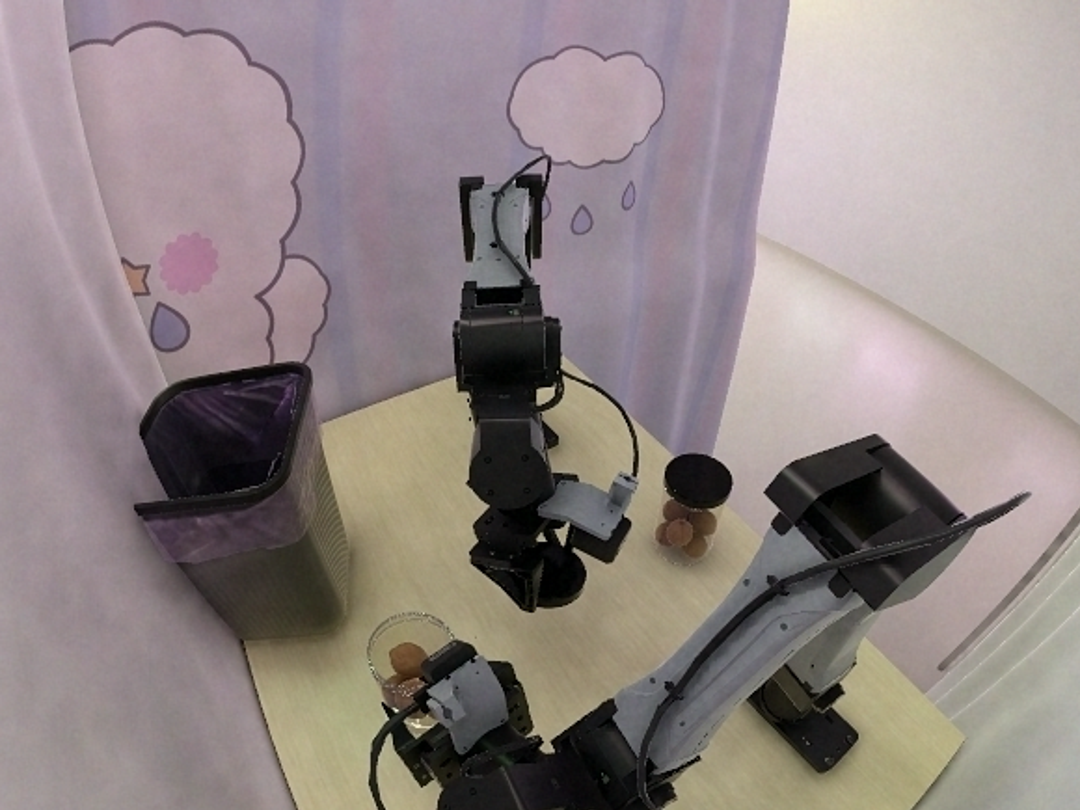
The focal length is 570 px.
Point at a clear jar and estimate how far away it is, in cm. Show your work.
Position in the image: (684, 524)
Opposite edges: (655, 520), (714, 538)
Span in pixels = √((714 − 655)² + (538 − 520)²) = 62 px
Physical span ≈ 8.0 cm
Depth = focal length × physical span / span in pixels = 570 × 8.0 / 62 = 73.5 cm
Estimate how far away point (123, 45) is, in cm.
40.2
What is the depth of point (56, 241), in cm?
33.2
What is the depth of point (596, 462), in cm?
89.6
